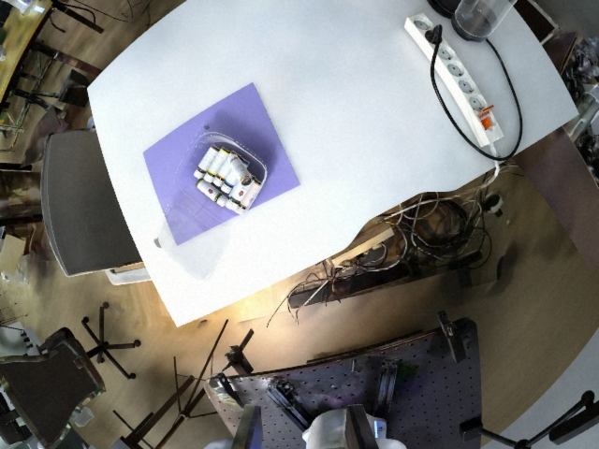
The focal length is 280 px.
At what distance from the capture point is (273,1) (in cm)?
52.9

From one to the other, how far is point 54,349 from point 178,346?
30.62 inches

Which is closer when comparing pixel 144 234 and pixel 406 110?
pixel 406 110

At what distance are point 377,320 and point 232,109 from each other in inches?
45.98

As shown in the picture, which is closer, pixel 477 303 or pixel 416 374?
pixel 416 374

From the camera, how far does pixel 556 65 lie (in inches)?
24.18

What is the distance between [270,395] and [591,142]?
1501 mm

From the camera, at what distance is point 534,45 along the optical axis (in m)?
0.427

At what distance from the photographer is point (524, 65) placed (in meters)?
0.443

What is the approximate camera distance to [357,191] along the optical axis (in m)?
0.541

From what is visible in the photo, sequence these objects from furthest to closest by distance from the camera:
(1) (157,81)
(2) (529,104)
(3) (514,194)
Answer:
(3) (514,194)
(1) (157,81)
(2) (529,104)

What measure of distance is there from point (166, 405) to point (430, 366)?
1415 millimetres

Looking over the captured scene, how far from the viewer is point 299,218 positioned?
22.20 inches

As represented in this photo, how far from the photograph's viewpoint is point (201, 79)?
1.883ft

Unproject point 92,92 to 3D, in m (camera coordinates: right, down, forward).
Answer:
(-0.654, -0.418, 0.636)

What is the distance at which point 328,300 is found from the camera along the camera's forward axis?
1298 mm

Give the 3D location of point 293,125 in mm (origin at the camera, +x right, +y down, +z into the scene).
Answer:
(-13, -204, 550)

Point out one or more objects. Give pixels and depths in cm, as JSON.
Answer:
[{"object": "white power strip", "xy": [460, 92], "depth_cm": 44.9}, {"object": "office chair", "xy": [40, 398], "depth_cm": 75.8}, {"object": "clear clamshell food box", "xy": [174, 238], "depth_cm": 58.7}, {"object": "white bottle", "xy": [213, 193], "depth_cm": 56.0}]
